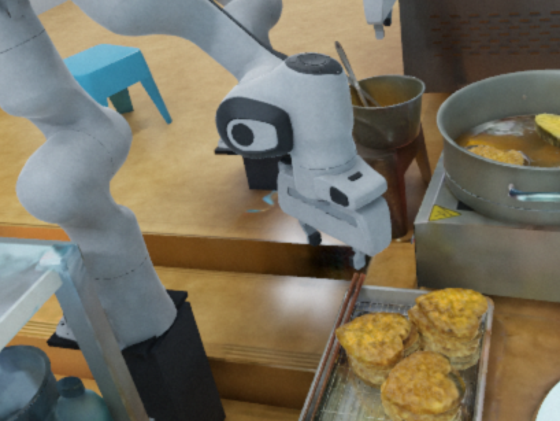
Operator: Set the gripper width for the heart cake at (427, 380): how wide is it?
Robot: 0.13 metres
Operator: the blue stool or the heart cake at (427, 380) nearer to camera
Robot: the heart cake
